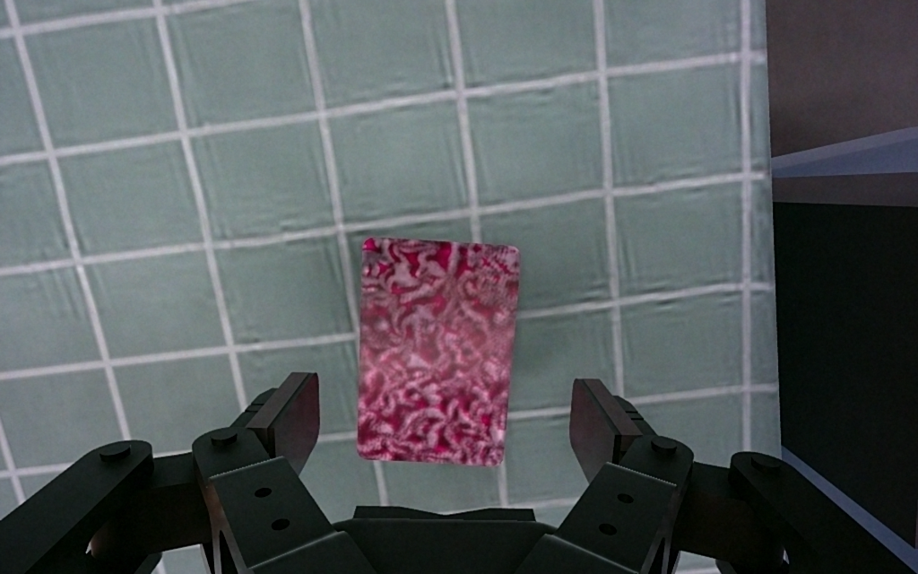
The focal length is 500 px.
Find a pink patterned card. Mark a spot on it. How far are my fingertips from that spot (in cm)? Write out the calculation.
Where the fingertips would meet: at (446, 401), depth ≈ 15.3 cm
Pink patterned card: at (456, 339), depth ≈ 18.3 cm
Ahead = object depth − fingertip depth = 18.3 − 15.3 = 3.0 cm
Right of the fingertips ≈ 0.3 cm
Down from the fingertips ≈ -1.6 cm
Total distance = √(ahead² + right² + down²) = √(3.0² + 0.3² + (-1.6)²) = 3.4 cm
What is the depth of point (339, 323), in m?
0.182
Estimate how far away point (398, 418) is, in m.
0.189
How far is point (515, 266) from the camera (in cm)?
17.8
